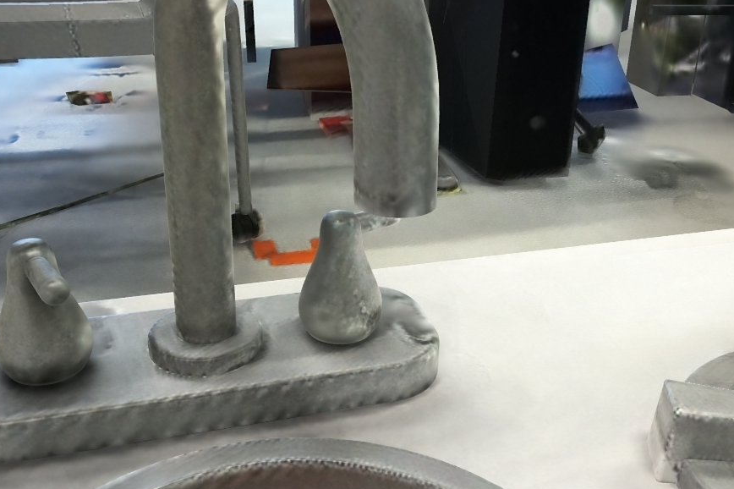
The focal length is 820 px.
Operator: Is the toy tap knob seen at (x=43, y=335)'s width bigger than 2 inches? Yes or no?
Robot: no
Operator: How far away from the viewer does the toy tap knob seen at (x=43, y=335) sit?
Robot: Around 9.6 inches.
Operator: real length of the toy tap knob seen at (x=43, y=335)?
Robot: Around 1.5 inches long.
